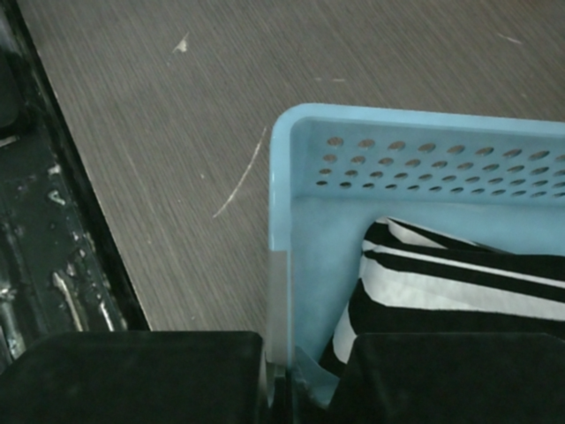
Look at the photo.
Measured from the camera, point [366, 299] is 6.0 inches away.
In camera coordinates, point [10, 44] has a depth of 8.8 inches.
From where the picture was taken, point [32, 307] is about 6.9 inches away.
In camera coordinates, point [161, 87] has a depth of 8.8 inches.
The camera's distance to point [8, 11] is greater than its distance to point [380, 214] by 1.9 inches.
